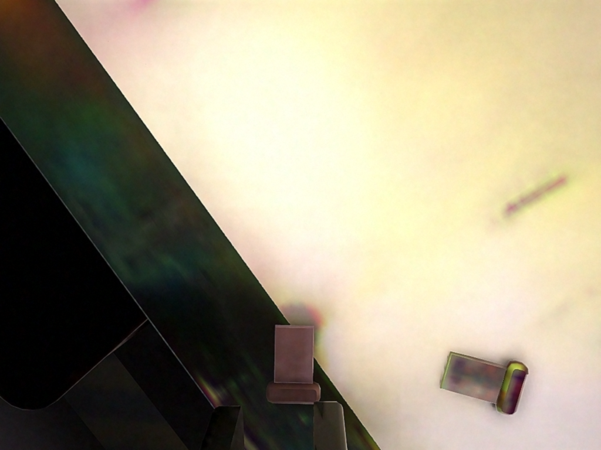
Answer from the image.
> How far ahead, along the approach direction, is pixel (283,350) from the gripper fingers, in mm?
16 mm
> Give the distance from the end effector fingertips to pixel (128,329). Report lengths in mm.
449 mm
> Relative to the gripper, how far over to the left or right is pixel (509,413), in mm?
58 mm to the right
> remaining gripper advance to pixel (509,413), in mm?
13 mm
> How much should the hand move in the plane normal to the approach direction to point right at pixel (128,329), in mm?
151 mm to the left, then 105 mm down
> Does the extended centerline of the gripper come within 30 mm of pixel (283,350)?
yes
